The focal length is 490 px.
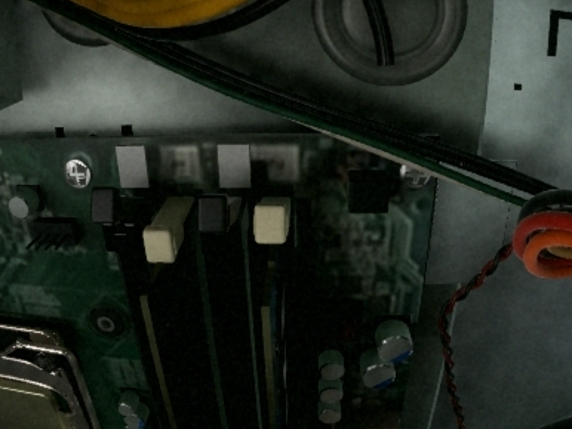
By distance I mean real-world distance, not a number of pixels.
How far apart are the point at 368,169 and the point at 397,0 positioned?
0.115ft

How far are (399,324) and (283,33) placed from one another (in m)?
0.071

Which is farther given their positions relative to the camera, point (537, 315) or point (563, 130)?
point (537, 315)

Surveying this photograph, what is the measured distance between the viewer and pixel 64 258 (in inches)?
4.42

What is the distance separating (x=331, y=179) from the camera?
3.98 inches

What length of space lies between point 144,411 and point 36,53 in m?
0.099

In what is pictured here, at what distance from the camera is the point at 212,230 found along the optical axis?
0.276 feet

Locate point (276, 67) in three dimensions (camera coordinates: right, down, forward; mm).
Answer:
(-2, -30, 98)

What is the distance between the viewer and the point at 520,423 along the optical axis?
141mm

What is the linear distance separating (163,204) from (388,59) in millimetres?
54

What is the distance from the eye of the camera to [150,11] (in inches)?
2.19

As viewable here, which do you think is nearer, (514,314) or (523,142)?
(523,142)

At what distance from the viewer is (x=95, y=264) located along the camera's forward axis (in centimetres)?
11.2

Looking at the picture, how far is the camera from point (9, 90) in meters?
0.091

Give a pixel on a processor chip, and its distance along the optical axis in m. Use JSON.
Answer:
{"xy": [25, 423], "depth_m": 0.131}

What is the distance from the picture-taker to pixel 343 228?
4.17 inches

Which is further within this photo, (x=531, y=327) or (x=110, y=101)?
(x=531, y=327)

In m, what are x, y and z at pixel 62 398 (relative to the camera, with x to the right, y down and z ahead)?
(-0.066, 0.055, 0.128)
